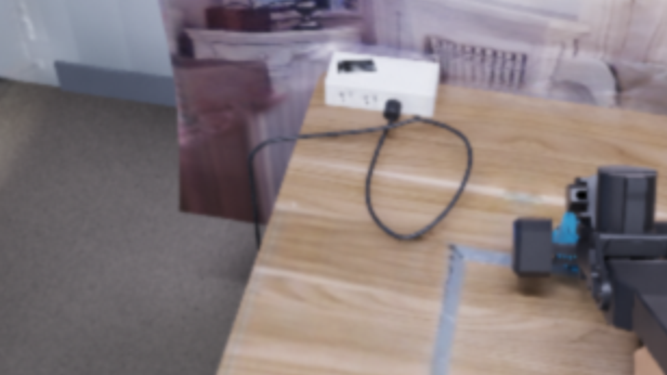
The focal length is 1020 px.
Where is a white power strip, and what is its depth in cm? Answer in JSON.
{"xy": [419, 98], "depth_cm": 129.6}
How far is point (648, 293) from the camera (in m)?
0.86
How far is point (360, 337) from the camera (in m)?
1.09
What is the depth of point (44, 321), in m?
2.07
